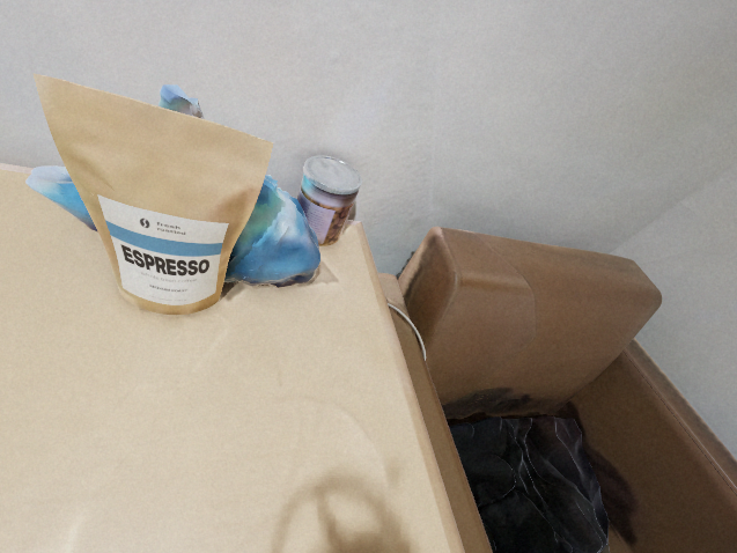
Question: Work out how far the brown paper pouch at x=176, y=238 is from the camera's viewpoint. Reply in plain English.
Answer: About 0.271 m.

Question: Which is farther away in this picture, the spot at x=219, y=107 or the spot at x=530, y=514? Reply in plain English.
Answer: I think the spot at x=530, y=514.

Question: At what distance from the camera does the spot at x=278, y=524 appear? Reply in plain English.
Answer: It's roughly 0.269 m from the lens.

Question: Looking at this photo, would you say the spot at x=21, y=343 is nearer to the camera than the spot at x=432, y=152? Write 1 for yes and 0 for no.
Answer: 1

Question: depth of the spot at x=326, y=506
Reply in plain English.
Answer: Depth: 0.294 m.

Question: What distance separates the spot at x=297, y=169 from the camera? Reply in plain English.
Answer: Close to 0.506 m.

